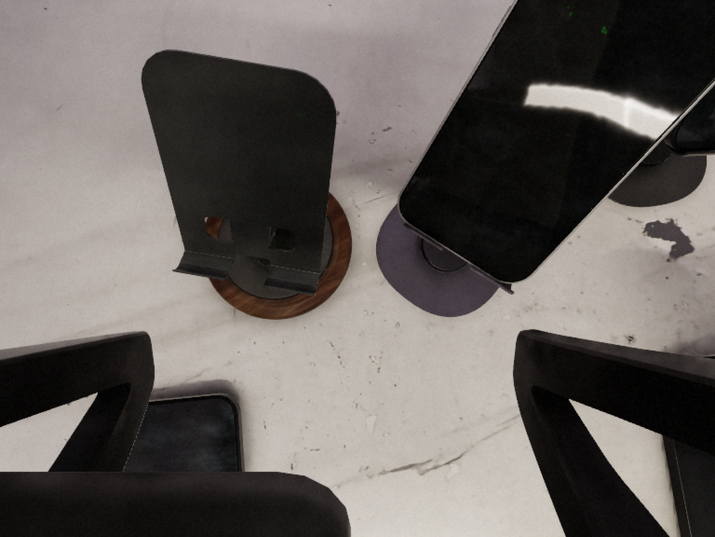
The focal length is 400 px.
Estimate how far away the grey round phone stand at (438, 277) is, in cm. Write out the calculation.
Real size ~ 7.8 cm
Edge pixels: (378, 234), (480, 306)
Apparent size = sqrt((480 - 378)**2 + (306 - 234)**2) = 125 px
Distance = focal length * real size / apparent size = 400 * 7.8 / 125 = 25.0 cm
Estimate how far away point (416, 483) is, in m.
0.239
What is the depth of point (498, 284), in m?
0.184
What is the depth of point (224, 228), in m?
0.251
